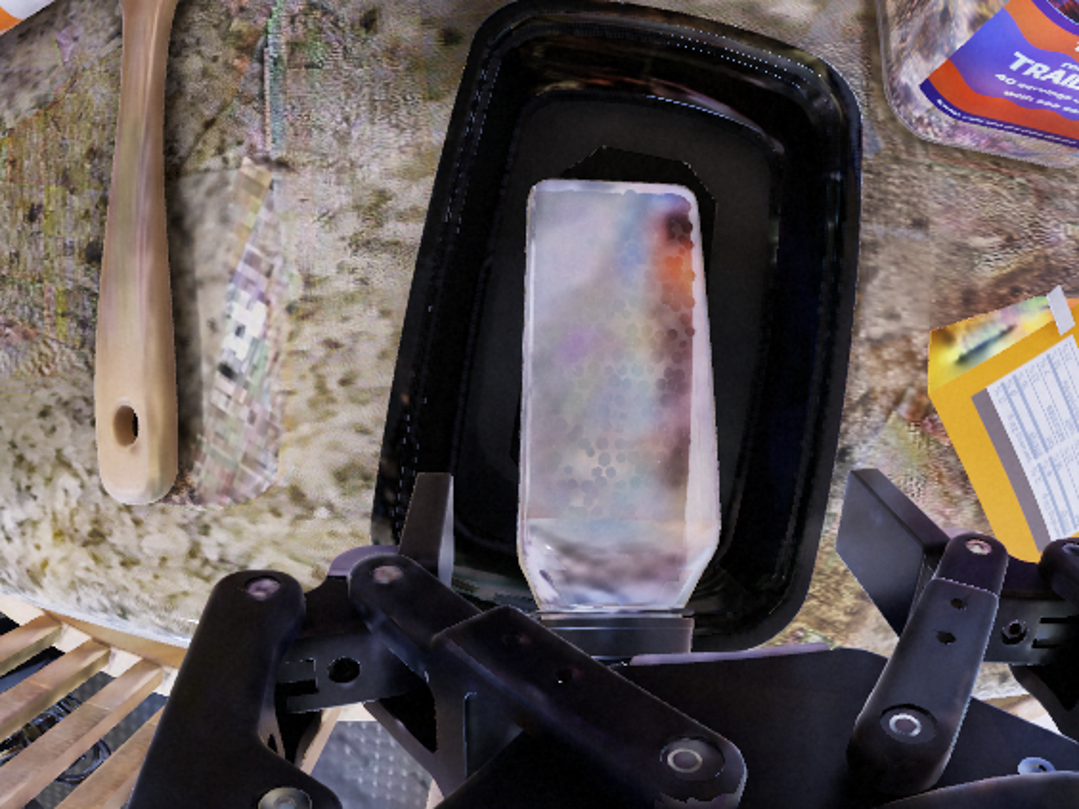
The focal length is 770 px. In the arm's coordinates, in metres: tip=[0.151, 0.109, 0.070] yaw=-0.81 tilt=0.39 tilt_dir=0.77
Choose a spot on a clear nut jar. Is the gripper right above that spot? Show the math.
Clear nut jar: pixel (991, 69)
Spot straight below the gripper: (626, 479)
Gap right in the image ≈ 0.141 m
Gap up in the image ≈ 0.136 m
Image right, in the arm's axes = (cos(yaw), sin(yaw)) = (cos(-0.81), sin(-0.81)) = (0.689, -0.724)
Image up, in the arm's axes = (-sin(yaw), cos(yaw)) = (0.724, 0.689)
Move = gap right × image right + gap up × image up = 0.141 × (0.689, -0.724) + 0.136 × (0.724, 0.689) = (0.196, -0.008) m
New position = tip + move = (0.151, 0.109) + (0.196, -0.008) = (0.347, 0.101) m
Length of the move = √(0.196² + (-0.008)²) = 0.196 m
Lined up (within 0.02 m)? 0.196 ≥ 0.02, so no
